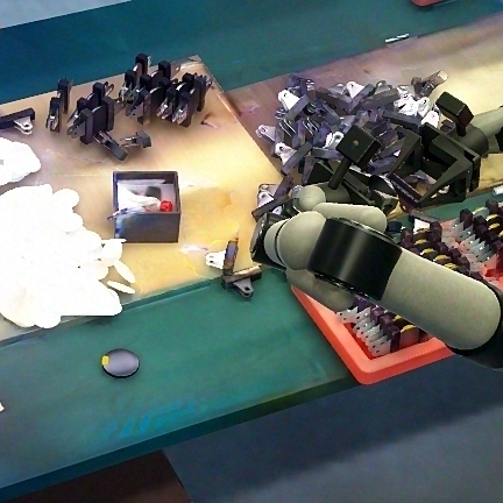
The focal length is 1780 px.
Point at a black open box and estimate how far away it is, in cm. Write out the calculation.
Pixel: (132, 220)
Endpoints: (144, 171), (144, 243)
Size in pixels = 243 − 171 = 72 px
Physical size ≈ 10.9 cm
Depth = focal length × physical size / size in pixels = 1780 × 10.9 / 72 = 269.5 cm
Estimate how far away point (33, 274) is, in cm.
250.5
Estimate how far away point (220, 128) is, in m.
2.80
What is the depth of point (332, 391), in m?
2.47
